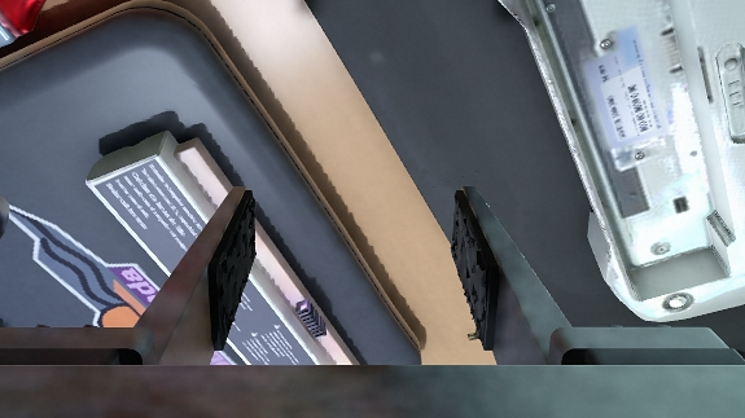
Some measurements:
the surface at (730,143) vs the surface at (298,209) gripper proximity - the surface at (298,209)
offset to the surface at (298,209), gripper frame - 1.0 inches to the left; 1.1 inches down; 3.1 inches forward
